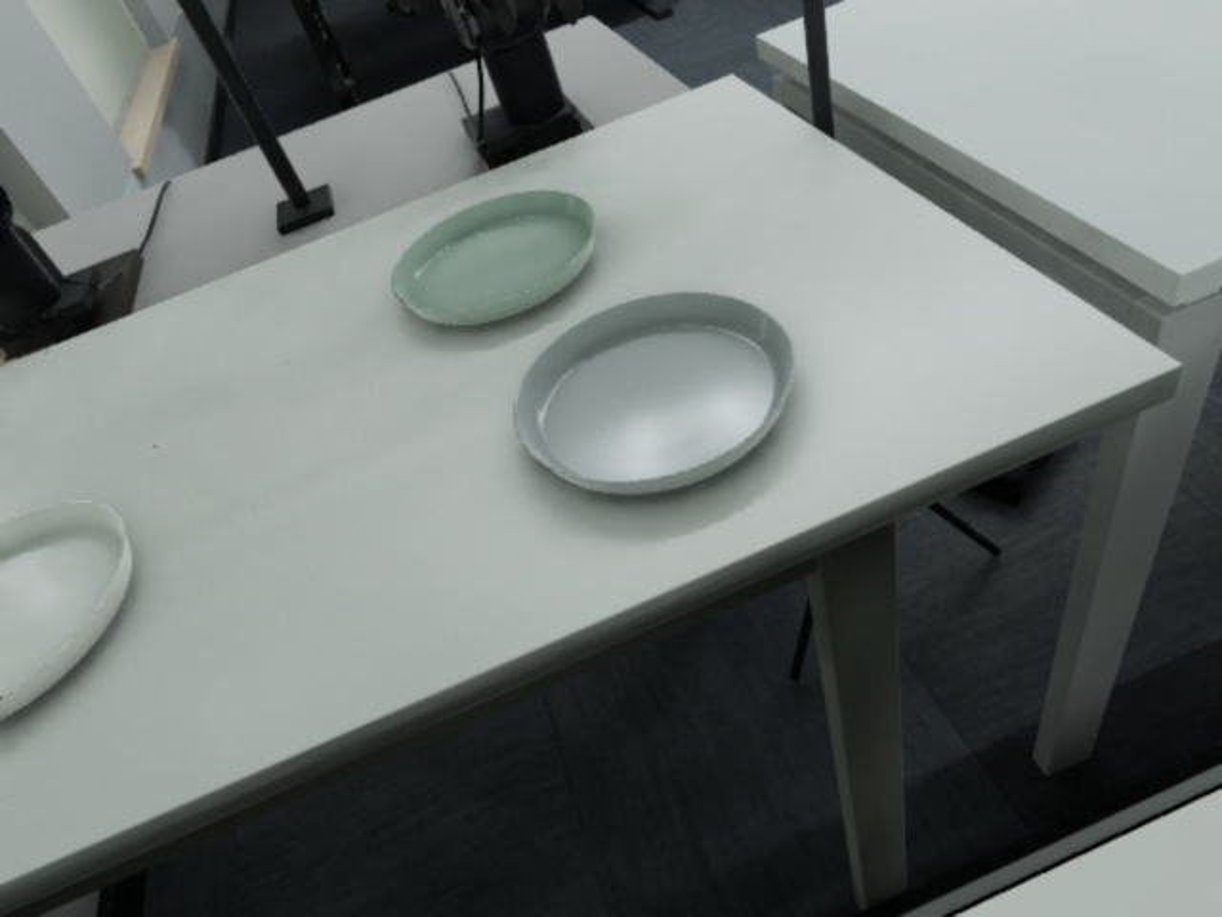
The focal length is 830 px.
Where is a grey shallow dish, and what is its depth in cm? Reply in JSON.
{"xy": [673, 413], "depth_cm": 53.4}
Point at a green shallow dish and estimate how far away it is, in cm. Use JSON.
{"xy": [445, 270], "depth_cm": 74.7}
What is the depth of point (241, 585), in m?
0.530
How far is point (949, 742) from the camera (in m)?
1.076
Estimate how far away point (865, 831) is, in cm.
77.5
